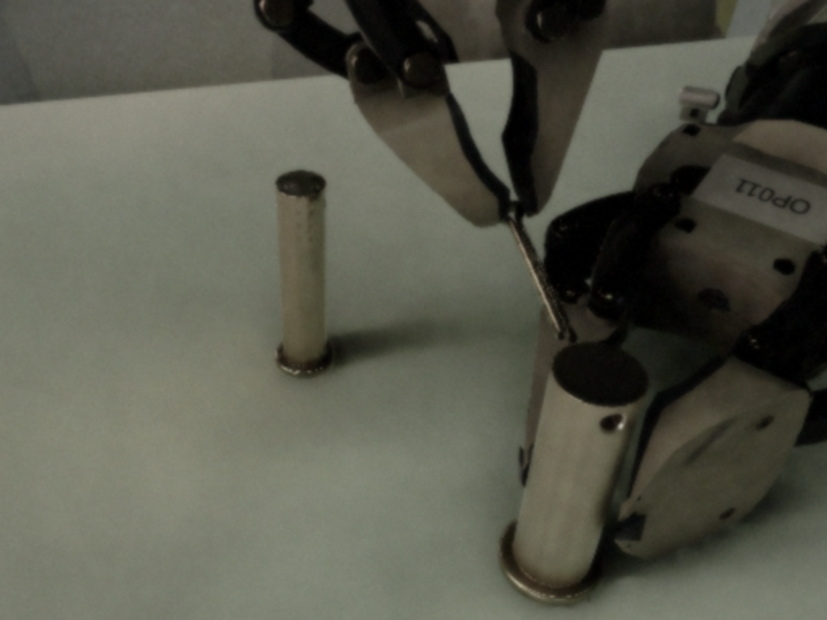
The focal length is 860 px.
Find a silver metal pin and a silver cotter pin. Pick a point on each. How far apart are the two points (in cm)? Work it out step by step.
Silver metal pin: at (559, 488), depth ≈ 18.4 cm
Silver cotter pin: at (555, 322), depth ≈ 19.0 cm
Offset across the image ≈ 3.5 cm
Depth offset = 19.0 − 18.4 = 0.6 cm
Total distance = √(offset across the image² + depth offset²) = √(3.5² + 0.6²) = 3.6 cm
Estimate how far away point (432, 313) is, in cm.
28.6
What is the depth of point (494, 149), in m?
0.368
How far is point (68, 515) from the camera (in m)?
0.221
